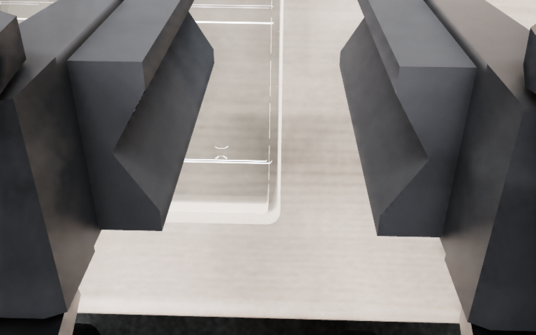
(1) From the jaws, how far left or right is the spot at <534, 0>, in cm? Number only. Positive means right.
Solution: +6.8
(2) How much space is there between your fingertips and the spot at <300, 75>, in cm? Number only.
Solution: 4.3
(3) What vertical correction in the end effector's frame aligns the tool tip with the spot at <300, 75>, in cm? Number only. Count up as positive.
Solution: -2.6
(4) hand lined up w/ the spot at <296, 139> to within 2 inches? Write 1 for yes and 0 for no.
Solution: 1
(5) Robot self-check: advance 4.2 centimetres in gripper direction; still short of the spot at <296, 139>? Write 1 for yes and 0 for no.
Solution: 0
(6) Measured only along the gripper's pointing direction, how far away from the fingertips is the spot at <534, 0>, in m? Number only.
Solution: 0.046
